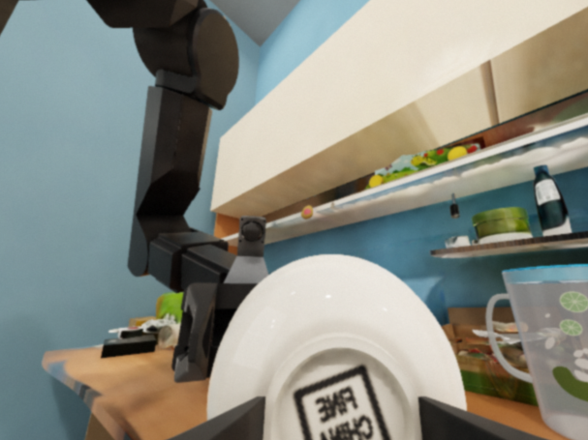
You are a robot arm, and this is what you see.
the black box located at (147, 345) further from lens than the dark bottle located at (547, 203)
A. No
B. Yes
B
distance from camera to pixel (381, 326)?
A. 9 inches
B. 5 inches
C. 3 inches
C
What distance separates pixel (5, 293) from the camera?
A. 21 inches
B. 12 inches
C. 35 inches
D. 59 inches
C
